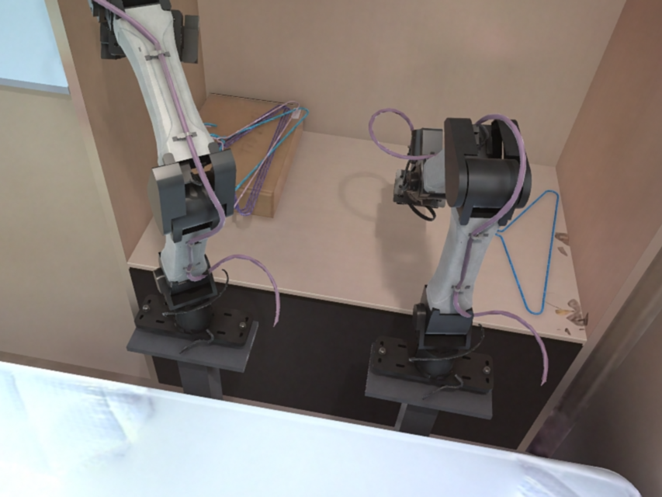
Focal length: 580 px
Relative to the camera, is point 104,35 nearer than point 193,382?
Yes.
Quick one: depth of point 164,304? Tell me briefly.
Close to 103.8 cm.
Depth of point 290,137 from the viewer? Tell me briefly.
Roughly 141.0 cm.
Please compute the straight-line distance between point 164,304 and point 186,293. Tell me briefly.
About 9.5 cm.
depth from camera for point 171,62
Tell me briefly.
About 65.1 cm from the camera.
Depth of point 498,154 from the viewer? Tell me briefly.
Point 498,154 sits about 78.8 cm away.
